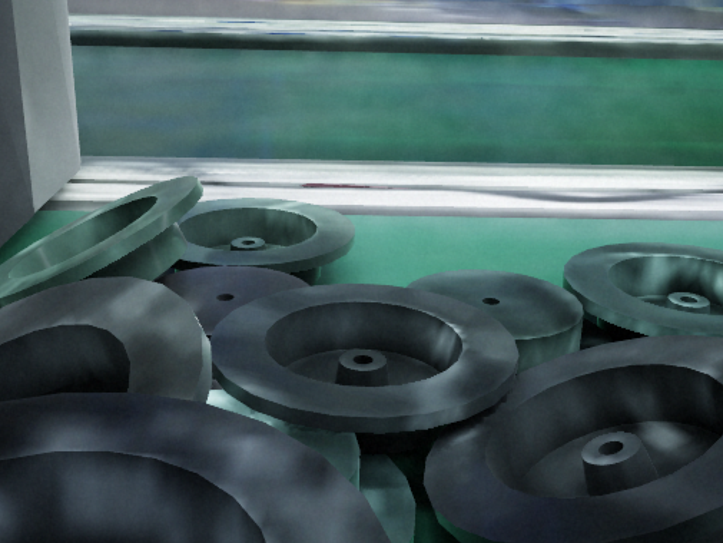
Query: closest to cam between point (362, 462) and point (358, 330)?
Result: Point (362, 462).
Query: So how far away from us is point (607, 529) in this picture?
Result: 82 mm.
Query: What distance is there between the dark disc near (311, 356) and point (550, 483)?
Result: 43 mm.
Query: Say the depth of the dark disc near (311, 356).
Result: 134 mm.
Query: Find the distance between point (161, 420) and point (206, 149).
Result: 236 mm.
